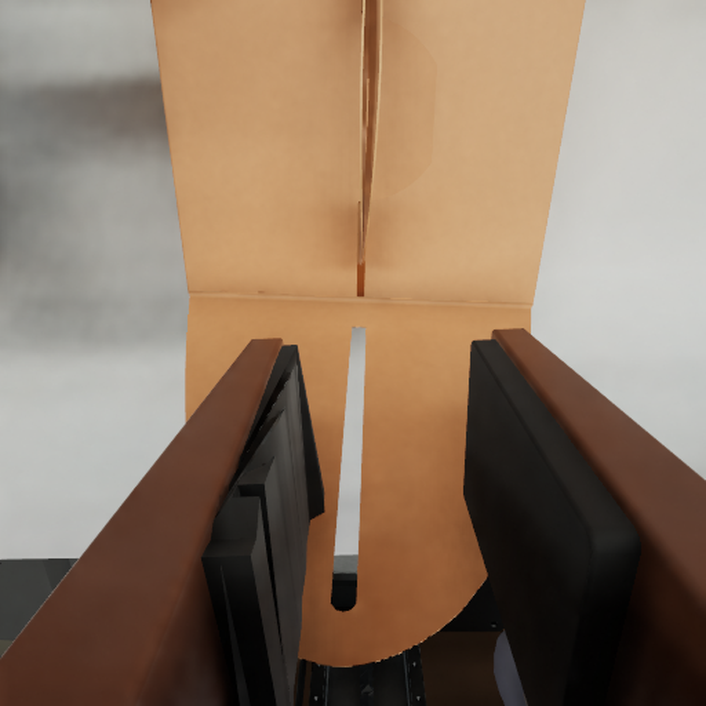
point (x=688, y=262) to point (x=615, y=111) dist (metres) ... 0.074
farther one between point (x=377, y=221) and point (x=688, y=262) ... point (x=688, y=262)
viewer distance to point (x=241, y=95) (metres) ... 0.112
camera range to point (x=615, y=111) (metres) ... 0.186
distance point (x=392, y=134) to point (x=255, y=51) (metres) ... 0.036
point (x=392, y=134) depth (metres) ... 0.115
